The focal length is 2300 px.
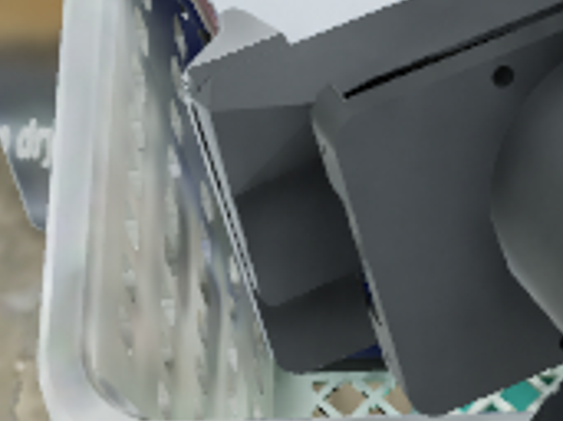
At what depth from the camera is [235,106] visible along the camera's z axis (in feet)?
1.28

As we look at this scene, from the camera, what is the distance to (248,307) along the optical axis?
709 mm

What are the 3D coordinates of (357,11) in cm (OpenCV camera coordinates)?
(1.7, -4.4, 51.0)

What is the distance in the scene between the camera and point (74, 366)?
1.606 feet

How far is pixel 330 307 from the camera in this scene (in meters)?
0.43

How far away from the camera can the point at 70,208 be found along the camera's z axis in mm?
509

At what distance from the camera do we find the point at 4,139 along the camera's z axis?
137.0cm

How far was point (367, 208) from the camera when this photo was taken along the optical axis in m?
0.39

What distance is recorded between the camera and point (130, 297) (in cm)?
53.9

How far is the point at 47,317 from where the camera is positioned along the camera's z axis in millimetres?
496
